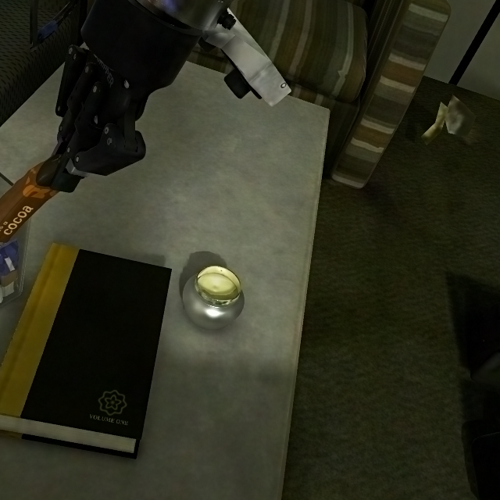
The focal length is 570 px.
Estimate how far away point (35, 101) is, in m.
1.023
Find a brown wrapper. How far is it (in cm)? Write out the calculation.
Position in the image: (37, 187)
Edges: (13, 185), (37, 210)
Apparent size = sqrt((37 - 13)**2 + (210 - 185)**2) = 35 px
Real size ~ 2.8 cm
Distance = focal length * real size / apparent size = 570 * 2.8 / 35 = 45.6 cm
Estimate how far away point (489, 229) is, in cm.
192.0
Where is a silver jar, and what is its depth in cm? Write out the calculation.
Position in the image: (206, 293)
Edges: (187, 317), (238, 279)
Apparent size = sqrt((238 - 187)**2 + (317 - 279)**2) = 64 px
Real size ~ 8.4 cm
Distance = focal length * real size / apparent size = 570 * 8.4 / 64 = 74.8 cm
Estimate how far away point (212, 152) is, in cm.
104.7
